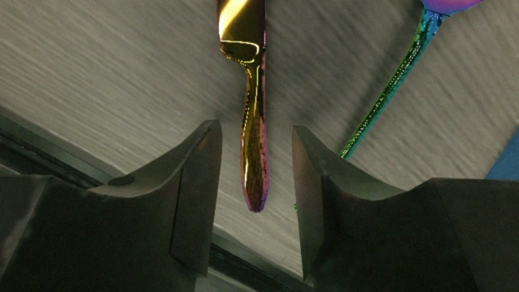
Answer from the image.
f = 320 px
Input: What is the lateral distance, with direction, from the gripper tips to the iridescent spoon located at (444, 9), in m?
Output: right by 0.066
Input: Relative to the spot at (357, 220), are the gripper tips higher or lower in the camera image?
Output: higher
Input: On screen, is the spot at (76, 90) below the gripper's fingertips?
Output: no
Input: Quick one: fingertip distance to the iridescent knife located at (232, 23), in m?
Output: 0.042
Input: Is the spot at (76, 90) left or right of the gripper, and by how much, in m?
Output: left by 0.084
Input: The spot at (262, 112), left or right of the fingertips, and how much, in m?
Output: right by 0.003
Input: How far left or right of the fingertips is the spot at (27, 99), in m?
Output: left by 0.110
